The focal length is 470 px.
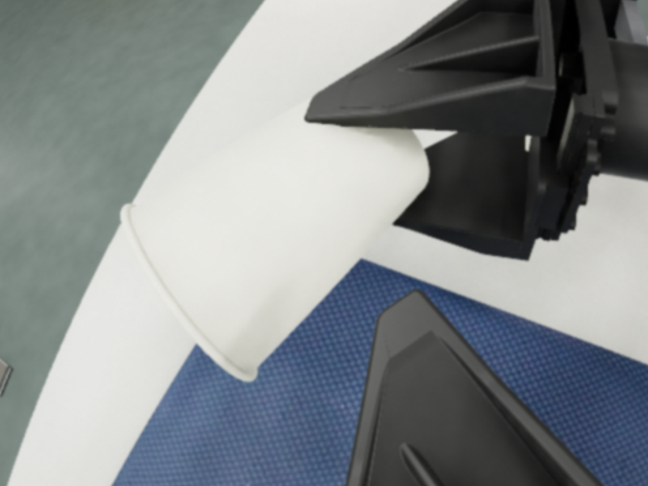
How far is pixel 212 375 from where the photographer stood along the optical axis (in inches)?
14.38

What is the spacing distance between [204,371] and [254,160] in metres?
0.268

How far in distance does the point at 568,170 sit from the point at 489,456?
0.105m

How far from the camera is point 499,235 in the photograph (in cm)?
18.5

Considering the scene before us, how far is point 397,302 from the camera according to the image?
10.7cm

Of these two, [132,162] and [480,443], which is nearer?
[480,443]

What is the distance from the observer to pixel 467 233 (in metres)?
0.189

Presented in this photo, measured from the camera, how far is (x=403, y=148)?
156mm

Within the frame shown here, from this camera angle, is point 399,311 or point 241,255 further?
point 241,255

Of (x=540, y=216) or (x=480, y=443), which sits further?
(x=540, y=216)

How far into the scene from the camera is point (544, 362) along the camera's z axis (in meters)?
0.318

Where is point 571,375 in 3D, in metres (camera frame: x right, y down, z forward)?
(0.184, 0.099, 0.308)

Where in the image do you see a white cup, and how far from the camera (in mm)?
(258, 233), 139 mm

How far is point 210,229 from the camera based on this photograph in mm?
136

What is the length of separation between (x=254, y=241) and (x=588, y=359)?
0.294m

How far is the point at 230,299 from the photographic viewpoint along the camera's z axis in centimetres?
13.6

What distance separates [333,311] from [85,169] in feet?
5.441

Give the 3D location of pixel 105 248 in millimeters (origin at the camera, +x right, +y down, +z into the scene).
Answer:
(-736, 18, 1468)
